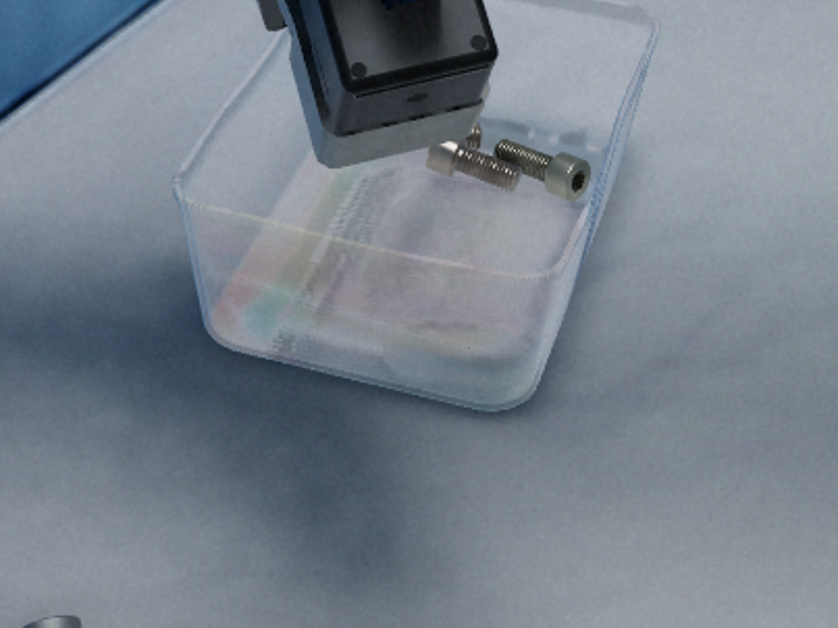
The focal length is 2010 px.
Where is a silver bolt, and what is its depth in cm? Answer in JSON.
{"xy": [568, 169], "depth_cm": 57.7}
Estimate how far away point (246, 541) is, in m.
0.472
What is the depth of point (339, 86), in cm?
35.3
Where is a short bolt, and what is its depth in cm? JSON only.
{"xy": [437, 157], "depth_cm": 58.6}
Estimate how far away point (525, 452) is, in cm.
50.1
